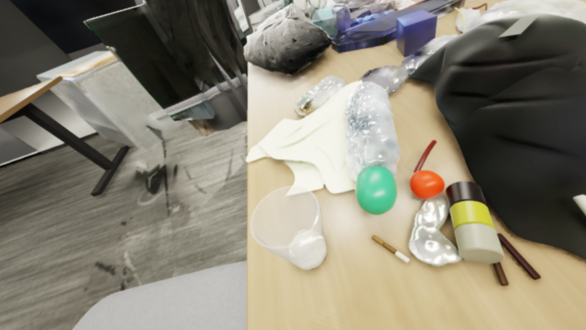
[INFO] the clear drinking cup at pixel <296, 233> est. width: 9.6 cm
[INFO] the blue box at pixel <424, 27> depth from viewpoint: 61.2 cm
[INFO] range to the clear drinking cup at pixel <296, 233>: 33.1 cm
